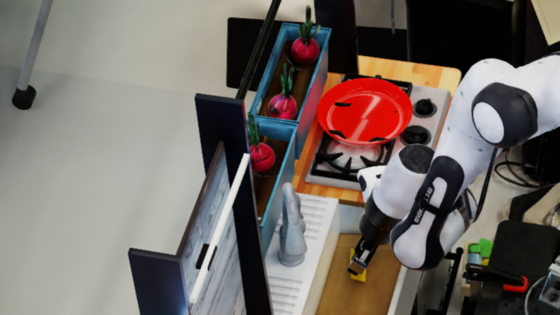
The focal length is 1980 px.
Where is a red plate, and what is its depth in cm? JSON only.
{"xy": [374, 122], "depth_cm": 379.4}
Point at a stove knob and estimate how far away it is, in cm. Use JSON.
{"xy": [411, 137], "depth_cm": 377.4}
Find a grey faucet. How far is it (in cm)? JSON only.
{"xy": [294, 249], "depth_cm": 343.7}
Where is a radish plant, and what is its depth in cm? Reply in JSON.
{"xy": [285, 103], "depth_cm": 366.1}
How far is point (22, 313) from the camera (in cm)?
432.2
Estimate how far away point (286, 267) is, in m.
3.601
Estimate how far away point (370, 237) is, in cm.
353.4
